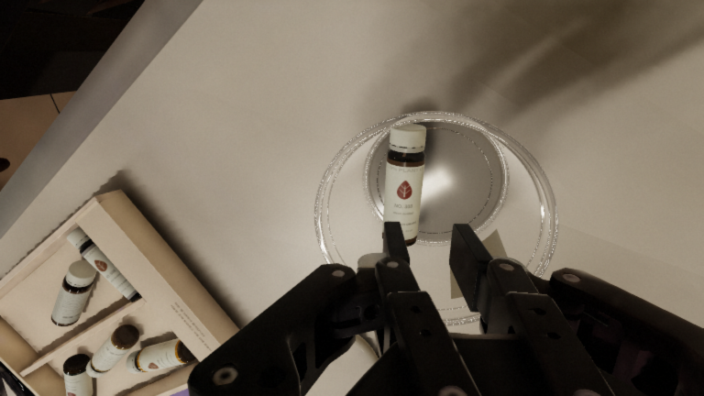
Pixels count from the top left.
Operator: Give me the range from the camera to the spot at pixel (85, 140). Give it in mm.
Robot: 305 mm, roughly.
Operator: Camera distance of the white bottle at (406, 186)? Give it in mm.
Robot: About 225 mm.
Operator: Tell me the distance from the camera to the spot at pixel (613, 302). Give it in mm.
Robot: Estimated at 104 mm.
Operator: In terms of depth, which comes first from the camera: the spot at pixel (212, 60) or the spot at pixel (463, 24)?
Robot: The spot at pixel (463, 24), it seems.
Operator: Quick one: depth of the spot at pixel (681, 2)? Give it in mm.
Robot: 183 mm or so.
